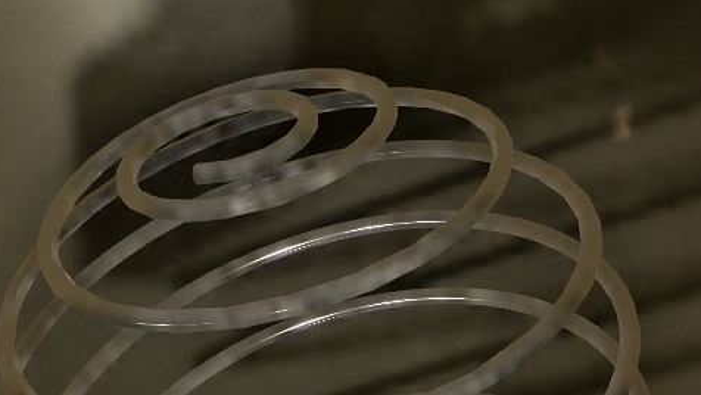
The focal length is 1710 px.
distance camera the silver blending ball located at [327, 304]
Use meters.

Approximately 0.11 m.

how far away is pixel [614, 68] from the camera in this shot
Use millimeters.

Somewhere near 157 mm.

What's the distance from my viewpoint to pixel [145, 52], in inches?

That's 6 in.

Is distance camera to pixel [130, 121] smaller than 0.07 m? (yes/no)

No.

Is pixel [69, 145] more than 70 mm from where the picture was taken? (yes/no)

Yes.

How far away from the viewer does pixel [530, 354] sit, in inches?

It's roughly 5 in from the lens.

